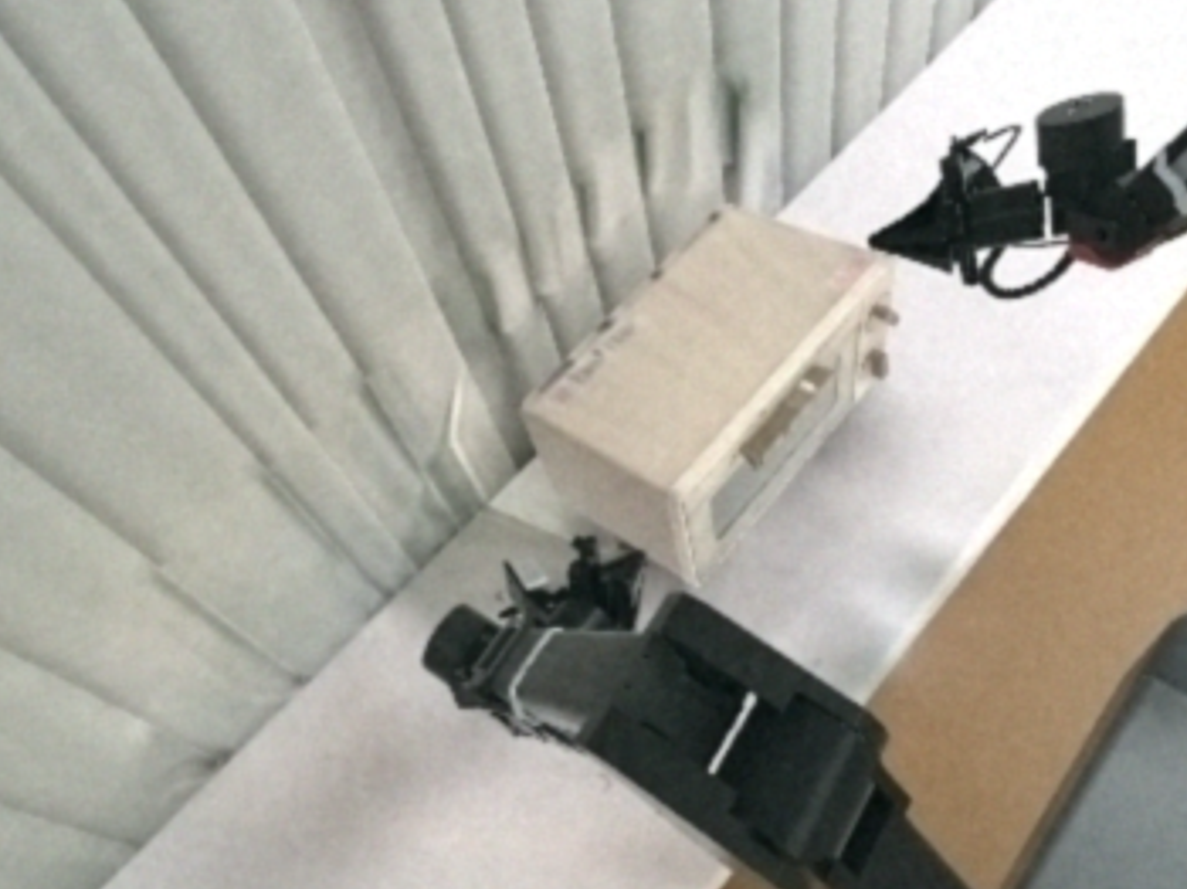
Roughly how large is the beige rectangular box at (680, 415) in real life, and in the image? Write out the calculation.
Physical span ≈ 38.9 cm
Edge pixels: (590, 516), (837, 240)
Span in pixels = √((837 - 590)² + (516 - 240)²) = 370 px
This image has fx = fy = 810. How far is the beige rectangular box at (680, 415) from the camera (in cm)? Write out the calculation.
Depth = focal length × physical span / span in pixels = 810 × 38.9 / 370 = 85.2 cm
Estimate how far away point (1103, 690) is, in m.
1.380
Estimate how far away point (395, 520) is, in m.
0.942
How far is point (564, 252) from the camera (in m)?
0.916
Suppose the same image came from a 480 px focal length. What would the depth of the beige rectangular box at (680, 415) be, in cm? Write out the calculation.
Depth = focal length × physical span / span in pixels = 480 × 38.9 / 370 = 50.5 cm
